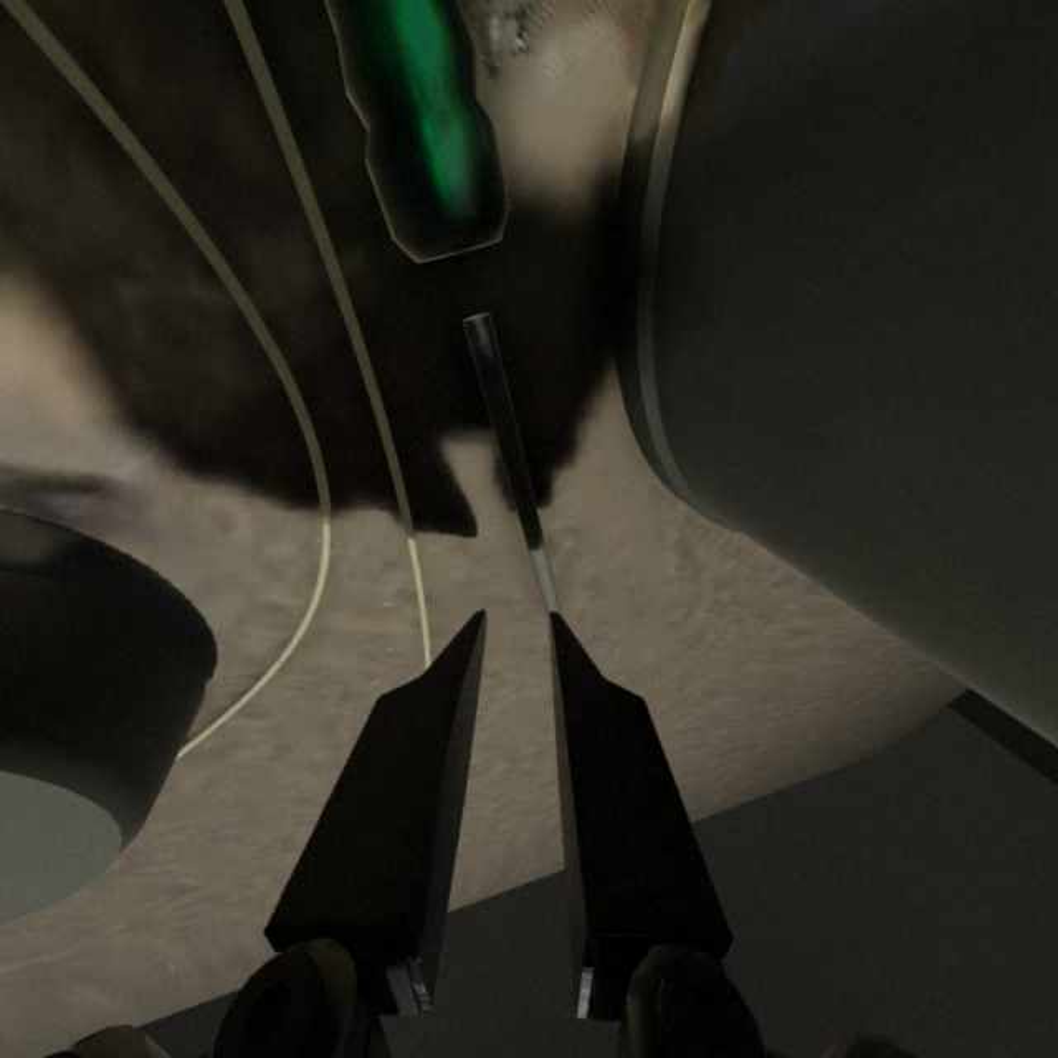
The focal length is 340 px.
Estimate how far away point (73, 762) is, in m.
0.064
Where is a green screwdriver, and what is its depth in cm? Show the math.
Pixel: (412, 96)
Edges: (368, 132), (480, 104)
Apparent span = sqrt((480 - 368)**2 + (132 - 104)**2) = 115 px
Real span ~ 1.7 cm
Depth = focal length * real span / apparent span = 340 * 1.7 / 115 = 5.0 cm
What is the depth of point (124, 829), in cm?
7.4
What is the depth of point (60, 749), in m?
0.063
